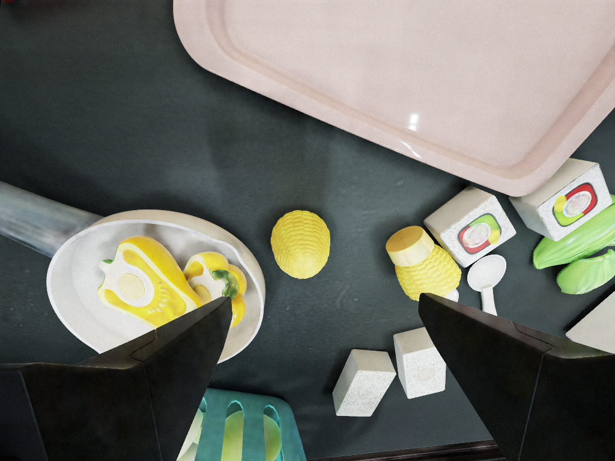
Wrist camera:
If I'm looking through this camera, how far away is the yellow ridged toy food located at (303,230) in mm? 137 mm.
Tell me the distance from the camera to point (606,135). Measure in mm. 153 mm.
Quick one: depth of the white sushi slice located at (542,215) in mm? 149 mm.
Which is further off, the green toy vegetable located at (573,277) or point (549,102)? The green toy vegetable located at (573,277).
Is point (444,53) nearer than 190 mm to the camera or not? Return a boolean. True
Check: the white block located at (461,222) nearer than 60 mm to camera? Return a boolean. False
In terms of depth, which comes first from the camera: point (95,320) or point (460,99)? Point (460,99).
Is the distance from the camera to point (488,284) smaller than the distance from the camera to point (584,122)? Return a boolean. False
